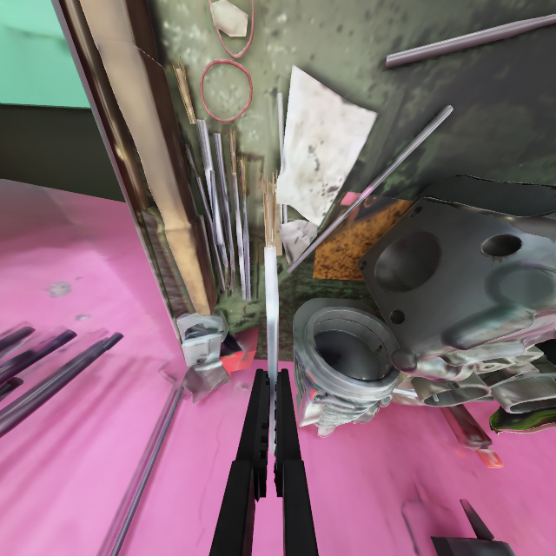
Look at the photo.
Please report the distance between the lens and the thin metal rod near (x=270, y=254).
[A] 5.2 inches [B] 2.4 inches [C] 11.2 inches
B
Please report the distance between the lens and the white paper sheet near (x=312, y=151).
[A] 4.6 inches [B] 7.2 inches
A
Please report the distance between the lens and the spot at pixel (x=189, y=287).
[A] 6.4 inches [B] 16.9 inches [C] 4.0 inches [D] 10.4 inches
A
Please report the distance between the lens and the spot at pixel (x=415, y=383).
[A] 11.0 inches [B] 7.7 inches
B
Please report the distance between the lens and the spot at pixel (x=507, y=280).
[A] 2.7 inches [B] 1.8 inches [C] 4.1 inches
A
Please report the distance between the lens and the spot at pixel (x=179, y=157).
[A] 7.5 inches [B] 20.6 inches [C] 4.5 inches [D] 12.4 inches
C
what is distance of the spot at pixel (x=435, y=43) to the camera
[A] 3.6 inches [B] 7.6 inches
A
